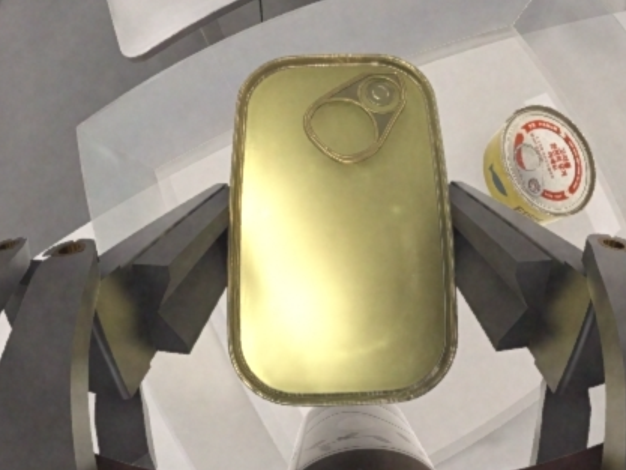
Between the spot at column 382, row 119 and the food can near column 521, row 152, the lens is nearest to the spot at column 382, row 119.
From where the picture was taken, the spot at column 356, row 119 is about 10 cm away.
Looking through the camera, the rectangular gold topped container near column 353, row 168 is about 9 cm away.
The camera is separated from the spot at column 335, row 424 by 14 cm.
